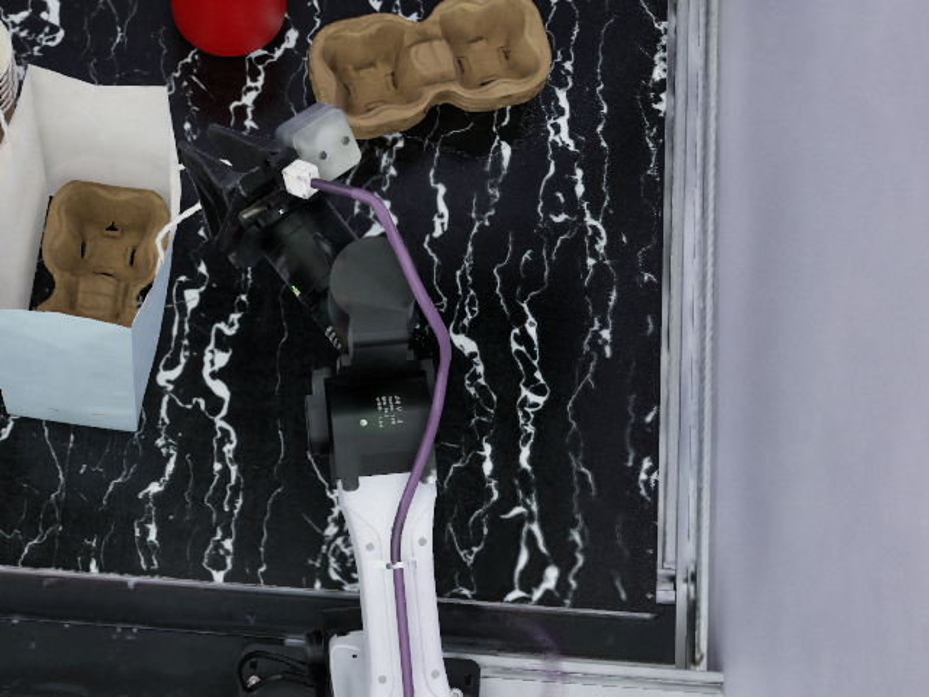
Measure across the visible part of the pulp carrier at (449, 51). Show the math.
Real span ≈ 21.5 cm
Opposite edges: (316, 82), (544, 29)
Span in pixels = sqrt((544 - 316)^2 + (82 - 29)^2) = 234 px
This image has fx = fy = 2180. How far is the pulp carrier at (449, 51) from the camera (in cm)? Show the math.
Distance = focal length * real span / span in pixels = 2180 * 21.5 / 234 = 200.3 cm
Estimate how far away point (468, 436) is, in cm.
193.4
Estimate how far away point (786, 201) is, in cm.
179.7
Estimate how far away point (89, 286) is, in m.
1.89
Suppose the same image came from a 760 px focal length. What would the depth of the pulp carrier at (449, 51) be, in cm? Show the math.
Distance = focal length * real span / span in pixels = 760 * 21.5 / 234 = 69.8 cm
